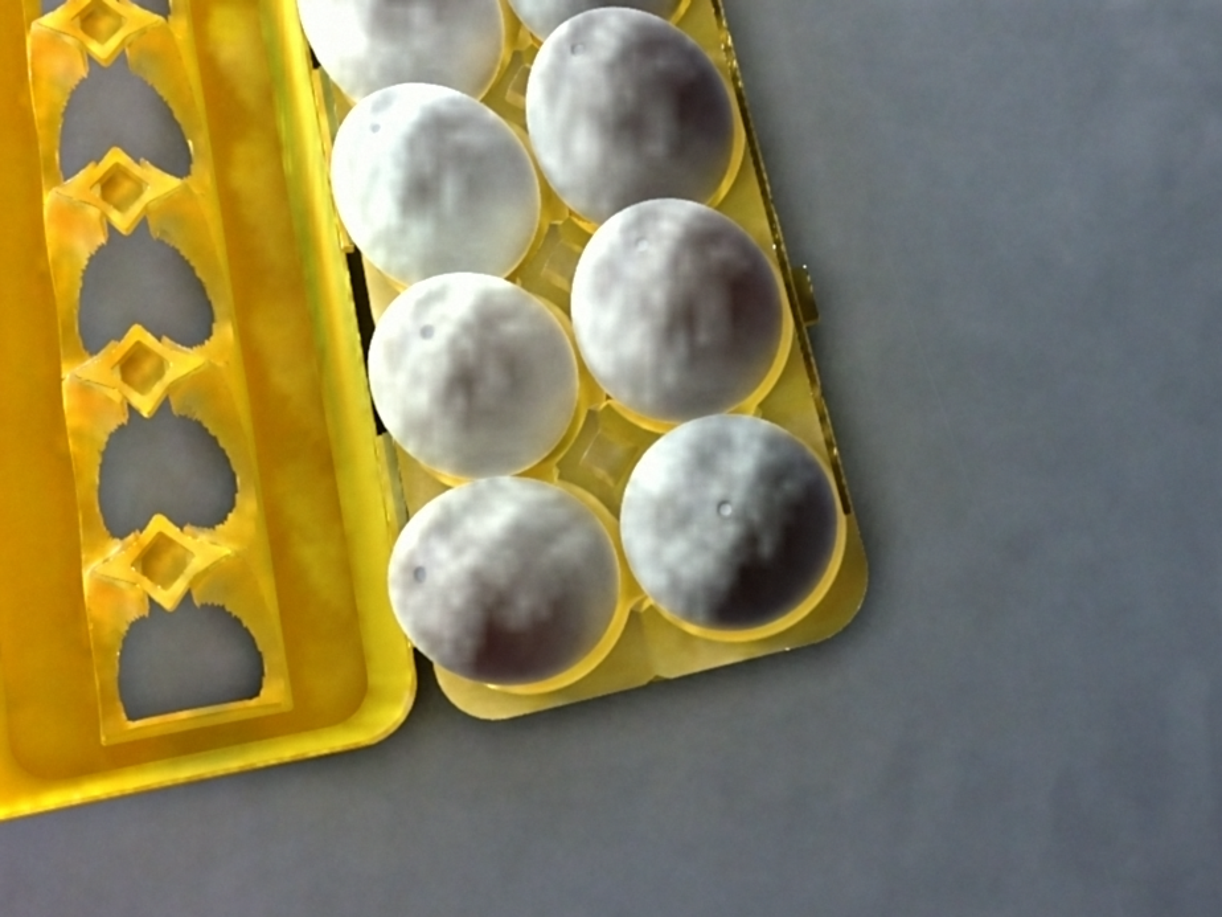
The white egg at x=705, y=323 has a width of 41 millimetres.
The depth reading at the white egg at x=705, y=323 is 210 millimetres.
